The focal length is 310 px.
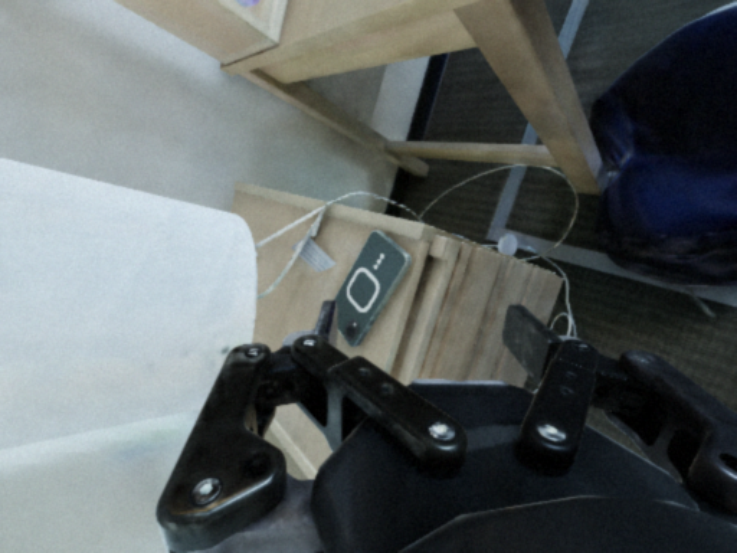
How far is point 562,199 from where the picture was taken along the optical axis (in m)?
0.901

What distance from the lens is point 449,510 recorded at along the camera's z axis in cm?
6.2

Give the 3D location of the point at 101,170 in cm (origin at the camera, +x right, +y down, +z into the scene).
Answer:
(-54.8, -21.7, 63.3)

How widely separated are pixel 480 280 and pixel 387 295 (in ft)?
0.523

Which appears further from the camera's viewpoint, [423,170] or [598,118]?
[423,170]

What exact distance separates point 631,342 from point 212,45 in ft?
3.817

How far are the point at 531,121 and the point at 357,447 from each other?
62.7 cm

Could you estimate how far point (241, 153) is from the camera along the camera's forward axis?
80.5 cm

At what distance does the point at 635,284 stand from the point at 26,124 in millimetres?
1331

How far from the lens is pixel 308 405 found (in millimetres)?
112

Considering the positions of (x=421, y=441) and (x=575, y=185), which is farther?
(x=575, y=185)

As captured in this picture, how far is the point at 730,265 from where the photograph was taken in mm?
629

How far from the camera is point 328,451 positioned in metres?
0.433

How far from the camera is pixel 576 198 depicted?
2.827ft

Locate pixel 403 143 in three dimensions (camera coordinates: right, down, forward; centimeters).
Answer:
(11.0, -41.7, 96.7)

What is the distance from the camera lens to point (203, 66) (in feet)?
2.278

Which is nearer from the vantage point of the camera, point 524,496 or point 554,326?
point 524,496
